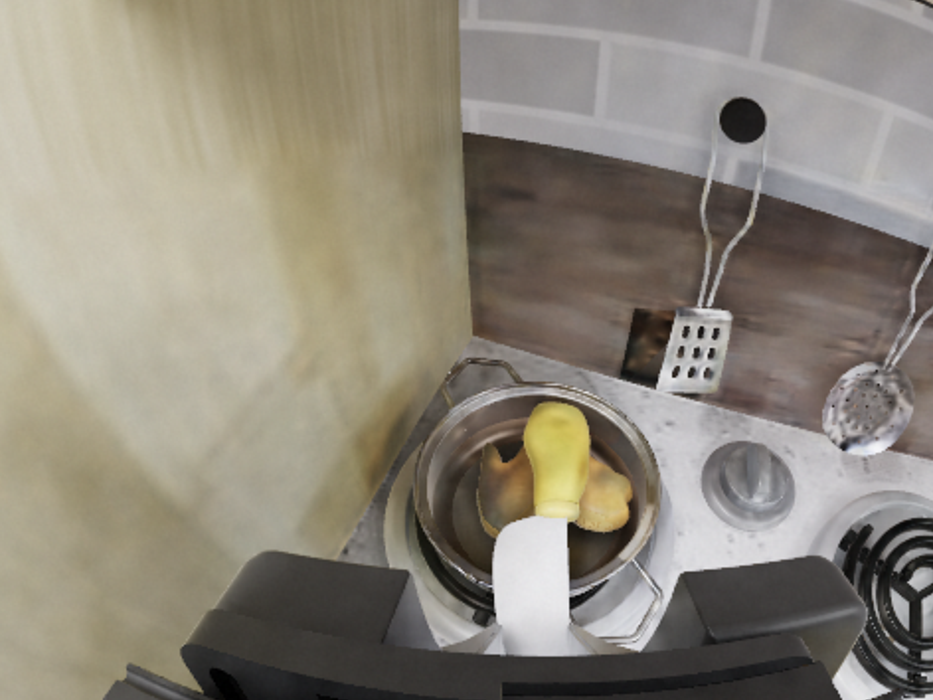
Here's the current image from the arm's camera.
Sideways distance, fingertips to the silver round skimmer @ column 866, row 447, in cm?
right: 17.7 cm
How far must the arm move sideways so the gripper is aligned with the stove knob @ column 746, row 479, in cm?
right: 10.6 cm
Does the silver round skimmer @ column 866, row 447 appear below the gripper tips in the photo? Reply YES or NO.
NO
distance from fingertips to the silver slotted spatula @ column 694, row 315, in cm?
15.4 cm
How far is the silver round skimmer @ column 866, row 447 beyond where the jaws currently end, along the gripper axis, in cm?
8.7 cm
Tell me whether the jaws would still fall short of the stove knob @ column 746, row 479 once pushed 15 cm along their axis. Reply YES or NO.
NO
